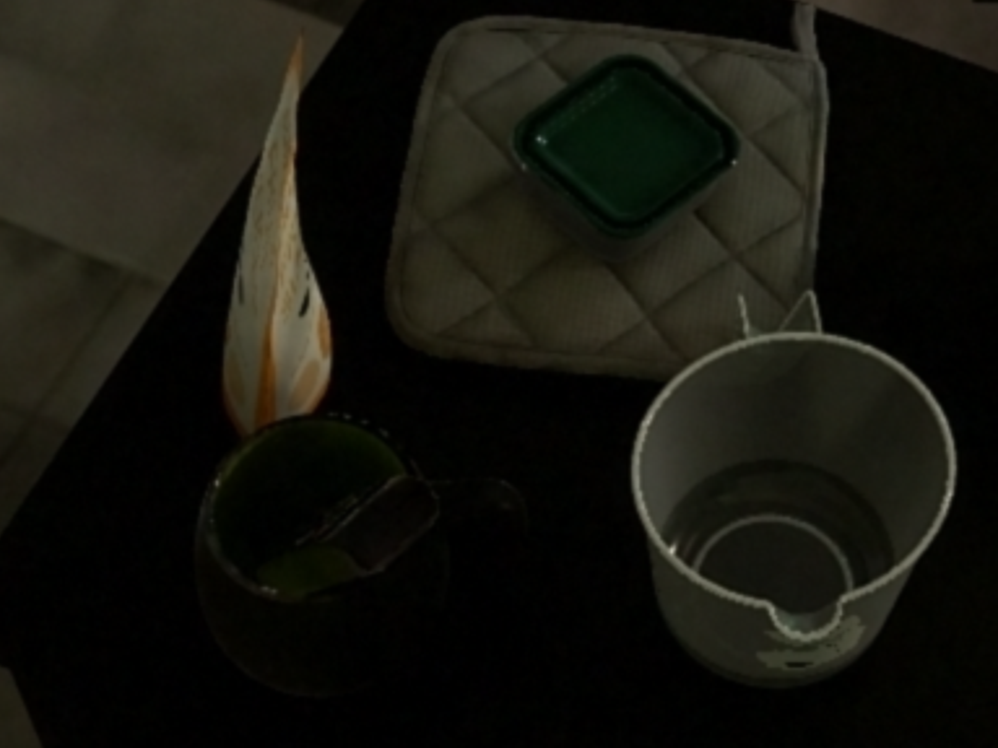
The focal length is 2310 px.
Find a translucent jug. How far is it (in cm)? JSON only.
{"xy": [817, 486], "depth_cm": 108.3}
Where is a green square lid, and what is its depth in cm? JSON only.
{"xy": [604, 133], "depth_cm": 114.6}
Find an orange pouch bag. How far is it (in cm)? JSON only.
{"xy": [274, 336], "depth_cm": 98.6}
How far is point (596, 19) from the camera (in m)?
1.26
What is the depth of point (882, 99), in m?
1.24
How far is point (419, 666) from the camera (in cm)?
102.5
